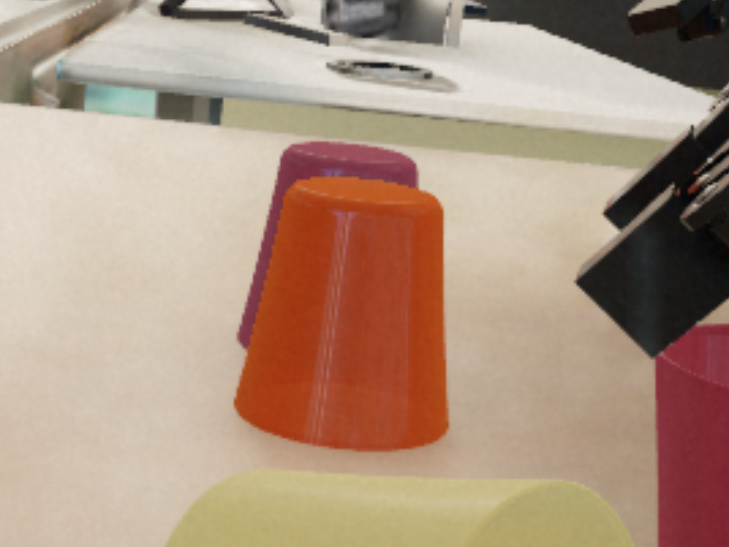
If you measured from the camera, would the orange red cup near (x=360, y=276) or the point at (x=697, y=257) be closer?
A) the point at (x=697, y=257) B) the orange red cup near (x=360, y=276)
A)

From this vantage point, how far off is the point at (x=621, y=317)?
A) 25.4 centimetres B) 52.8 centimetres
A)

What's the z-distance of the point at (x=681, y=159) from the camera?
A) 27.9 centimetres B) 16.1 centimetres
A)

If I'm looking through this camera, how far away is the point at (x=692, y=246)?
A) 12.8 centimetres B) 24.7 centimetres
B)

